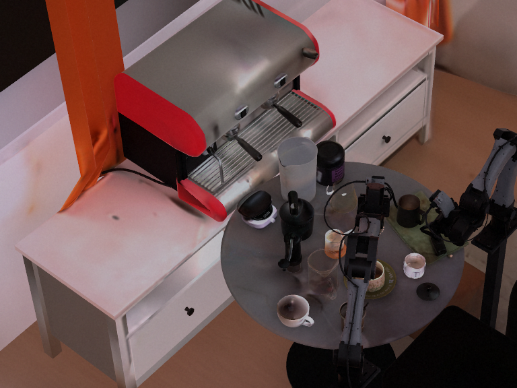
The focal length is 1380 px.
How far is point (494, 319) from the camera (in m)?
4.892
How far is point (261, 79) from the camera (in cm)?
460.9
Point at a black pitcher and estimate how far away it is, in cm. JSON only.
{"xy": [408, 203], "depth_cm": 458.9}
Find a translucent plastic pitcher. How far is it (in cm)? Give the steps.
Pixel: (303, 180)
Edge pixels: (279, 169), (316, 169)
Apparent size = 316 - 279 = 37 px
Real size ~ 12.1 cm
Distance = focal length * real size / apparent size = 1380 * 12.1 / 37 = 451.3 cm
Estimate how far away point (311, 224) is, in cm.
452.2
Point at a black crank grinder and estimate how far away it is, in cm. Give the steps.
Pixel: (297, 217)
Edge pixels: (279, 214), (313, 216)
Apparent size = sqrt((313 - 279)**2 + (216 - 214)**2) = 34 px
Real size ~ 11.2 cm
Distance = focal length * real size / apparent size = 1380 * 11.2 / 34 = 454.6 cm
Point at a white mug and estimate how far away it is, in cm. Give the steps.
Pixel: (299, 311)
Edge pixels: (277, 311), (308, 310)
Apparent size = sqrt((308 - 277)**2 + (311 - 310)**2) = 31 px
Real size ~ 9.8 cm
Distance = focal length * real size / apparent size = 1380 * 9.8 / 31 = 436.3 cm
